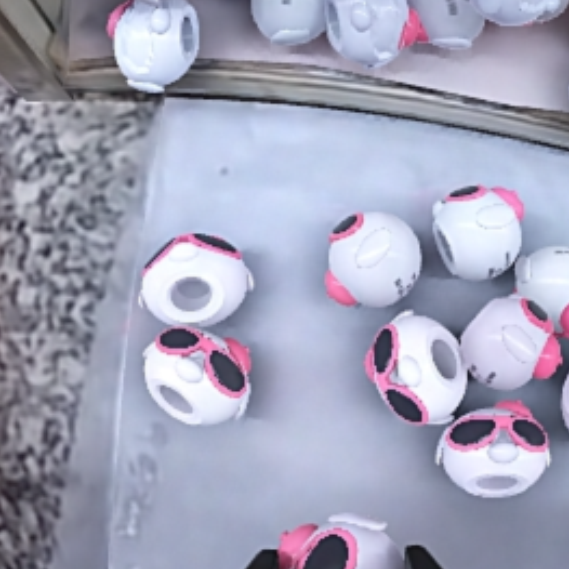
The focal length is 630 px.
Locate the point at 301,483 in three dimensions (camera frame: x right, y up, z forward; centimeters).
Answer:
(0.4, -5.2, 15.7)

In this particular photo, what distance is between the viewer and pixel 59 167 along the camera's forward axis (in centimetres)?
18.1

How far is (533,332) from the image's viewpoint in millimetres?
133

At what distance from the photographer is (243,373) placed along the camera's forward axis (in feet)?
0.485

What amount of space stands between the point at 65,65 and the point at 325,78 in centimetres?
7.7

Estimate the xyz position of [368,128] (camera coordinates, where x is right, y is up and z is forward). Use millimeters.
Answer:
(23, 44, 172)

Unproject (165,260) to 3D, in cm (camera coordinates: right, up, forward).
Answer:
(-2.8, 0.6, 14.9)

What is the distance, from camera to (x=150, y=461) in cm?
16.0

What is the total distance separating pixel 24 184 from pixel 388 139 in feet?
0.355

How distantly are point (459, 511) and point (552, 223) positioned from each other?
0.277 feet

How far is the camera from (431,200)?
0.554 feet

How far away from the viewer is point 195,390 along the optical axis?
0.141 metres

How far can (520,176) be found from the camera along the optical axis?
6.64 inches

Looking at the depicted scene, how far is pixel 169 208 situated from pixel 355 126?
56 millimetres

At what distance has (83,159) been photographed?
0.593 ft

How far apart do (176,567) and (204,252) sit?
0.275ft

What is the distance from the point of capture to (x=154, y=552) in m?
0.155
